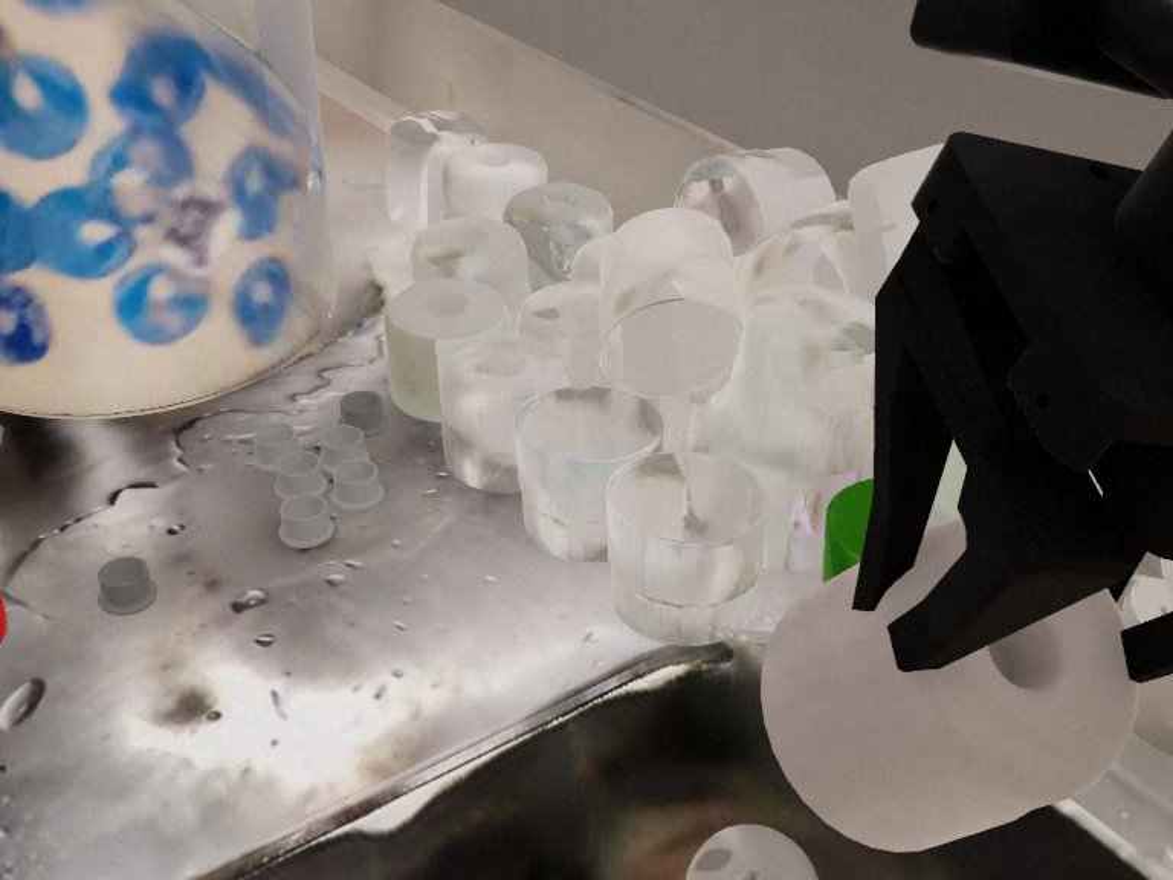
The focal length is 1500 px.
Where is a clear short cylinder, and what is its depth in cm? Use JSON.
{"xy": [663, 556], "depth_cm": 54.2}
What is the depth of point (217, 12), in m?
0.62
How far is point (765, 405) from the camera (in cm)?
57.0
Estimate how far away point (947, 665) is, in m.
0.28
